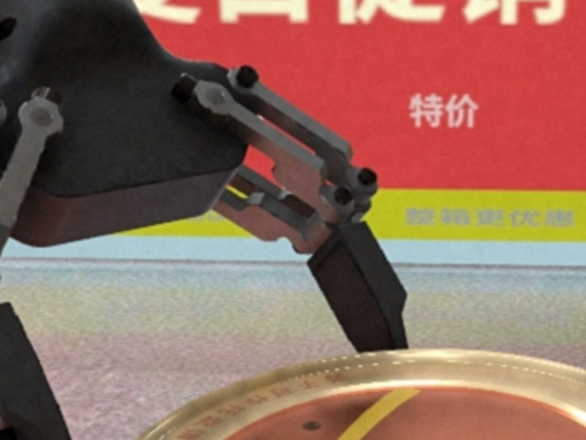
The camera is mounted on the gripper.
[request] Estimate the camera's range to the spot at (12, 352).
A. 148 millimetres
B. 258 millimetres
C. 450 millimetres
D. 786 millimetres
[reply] B.
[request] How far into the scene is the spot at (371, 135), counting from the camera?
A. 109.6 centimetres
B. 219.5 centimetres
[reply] B.
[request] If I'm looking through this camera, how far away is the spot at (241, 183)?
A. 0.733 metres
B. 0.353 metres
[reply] B.
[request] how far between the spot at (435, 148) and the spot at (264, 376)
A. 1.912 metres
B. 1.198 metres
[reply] A.
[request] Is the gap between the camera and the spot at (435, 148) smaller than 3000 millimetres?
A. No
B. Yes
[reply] B.
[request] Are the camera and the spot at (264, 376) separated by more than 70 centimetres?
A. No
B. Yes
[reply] A.
